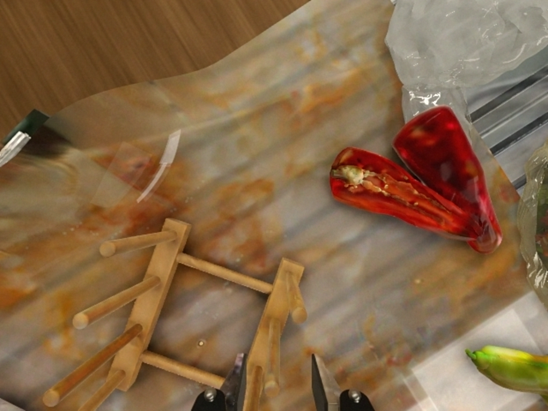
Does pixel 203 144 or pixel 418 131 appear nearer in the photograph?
pixel 418 131

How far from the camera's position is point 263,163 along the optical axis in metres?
0.25

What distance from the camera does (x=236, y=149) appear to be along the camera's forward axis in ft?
0.81

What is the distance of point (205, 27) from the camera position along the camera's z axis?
3.367ft

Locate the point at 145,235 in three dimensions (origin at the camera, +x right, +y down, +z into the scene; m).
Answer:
(-0.092, 0.022, 0.180)

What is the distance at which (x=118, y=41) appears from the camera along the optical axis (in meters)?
1.02

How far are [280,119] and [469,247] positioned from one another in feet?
0.74

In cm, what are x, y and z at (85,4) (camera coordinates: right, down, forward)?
(-77.0, -81.9, 102.7)

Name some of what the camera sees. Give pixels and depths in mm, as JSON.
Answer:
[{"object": "green pepper", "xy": [532, 374], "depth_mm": 217}, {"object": "wooden rack", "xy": [260, 370], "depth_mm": 221}, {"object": "cut red pepper", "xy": [402, 200], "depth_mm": 228}, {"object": "long red pepper", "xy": [447, 152], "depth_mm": 209}]

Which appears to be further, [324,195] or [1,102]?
[1,102]

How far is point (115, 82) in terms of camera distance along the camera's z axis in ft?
3.33

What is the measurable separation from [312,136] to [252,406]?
0.753ft

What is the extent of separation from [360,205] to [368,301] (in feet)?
0.31

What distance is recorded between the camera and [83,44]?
3.347ft

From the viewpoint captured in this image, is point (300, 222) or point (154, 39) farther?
point (154, 39)

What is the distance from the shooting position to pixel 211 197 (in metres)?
0.25

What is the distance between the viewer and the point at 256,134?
249mm

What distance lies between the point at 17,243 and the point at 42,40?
128.6cm
